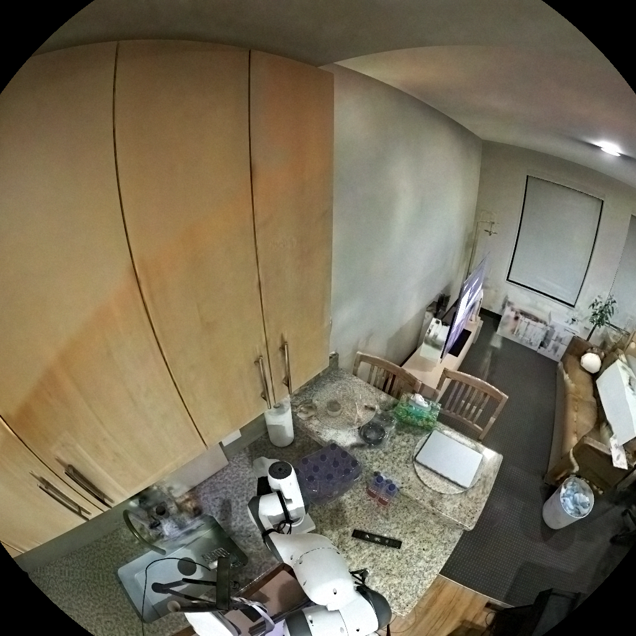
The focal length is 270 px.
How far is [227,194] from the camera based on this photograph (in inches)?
19.03

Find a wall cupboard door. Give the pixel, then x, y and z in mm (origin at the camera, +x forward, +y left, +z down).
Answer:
(281, 238), at (636, 90, -197)

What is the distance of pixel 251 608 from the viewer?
0.59 meters

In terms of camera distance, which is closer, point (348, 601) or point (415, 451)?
point (348, 601)

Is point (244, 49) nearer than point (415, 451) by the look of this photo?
Yes

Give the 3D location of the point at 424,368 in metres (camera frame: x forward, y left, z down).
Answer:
(2.450, -1.042, 0.495)

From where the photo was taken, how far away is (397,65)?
2.649ft

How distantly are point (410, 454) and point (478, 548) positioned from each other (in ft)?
4.37

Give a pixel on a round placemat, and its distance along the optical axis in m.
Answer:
(361, 407), 1.422 m

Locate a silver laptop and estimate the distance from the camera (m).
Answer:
(434, 451), 1.126 m

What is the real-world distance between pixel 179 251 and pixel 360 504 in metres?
1.25

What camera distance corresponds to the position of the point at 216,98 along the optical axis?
366 mm

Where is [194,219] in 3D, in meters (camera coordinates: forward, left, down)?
(0.454, 0.238, -0.189)

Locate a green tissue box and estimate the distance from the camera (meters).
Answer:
[415, 408], 1.292 meters

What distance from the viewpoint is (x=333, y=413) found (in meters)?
1.35

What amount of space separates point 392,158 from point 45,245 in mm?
1731

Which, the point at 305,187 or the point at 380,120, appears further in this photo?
the point at 380,120

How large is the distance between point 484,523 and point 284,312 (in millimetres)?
2295

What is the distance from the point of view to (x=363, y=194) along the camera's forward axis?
135.3 cm

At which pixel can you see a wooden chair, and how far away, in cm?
[391,369], 160.6 cm

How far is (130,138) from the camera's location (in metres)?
0.30

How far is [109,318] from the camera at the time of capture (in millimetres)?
388
